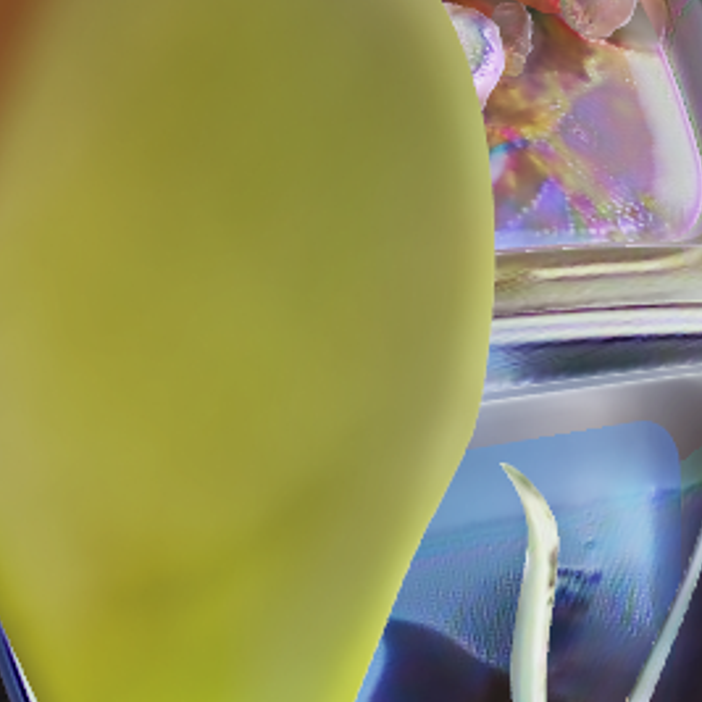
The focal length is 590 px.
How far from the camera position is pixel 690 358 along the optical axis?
139 millimetres

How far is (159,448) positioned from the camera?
60 millimetres

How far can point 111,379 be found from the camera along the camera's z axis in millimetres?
60

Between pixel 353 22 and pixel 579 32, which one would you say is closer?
pixel 353 22

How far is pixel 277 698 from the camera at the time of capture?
53mm

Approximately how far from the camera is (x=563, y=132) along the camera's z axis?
167 mm

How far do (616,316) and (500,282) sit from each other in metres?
0.030

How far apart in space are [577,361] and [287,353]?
0.095 metres

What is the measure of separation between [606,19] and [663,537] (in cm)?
18.4

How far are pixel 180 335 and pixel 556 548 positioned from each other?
6.46 inches

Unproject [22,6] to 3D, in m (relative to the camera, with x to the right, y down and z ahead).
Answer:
(-0.032, -0.041, 0.051)

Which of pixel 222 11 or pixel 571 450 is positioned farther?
pixel 571 450

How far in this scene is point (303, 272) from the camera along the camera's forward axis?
0.061 m

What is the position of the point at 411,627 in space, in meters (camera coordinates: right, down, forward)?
(0.023, 0.093, 0.185)

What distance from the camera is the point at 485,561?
189 mm

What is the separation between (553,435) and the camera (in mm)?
194
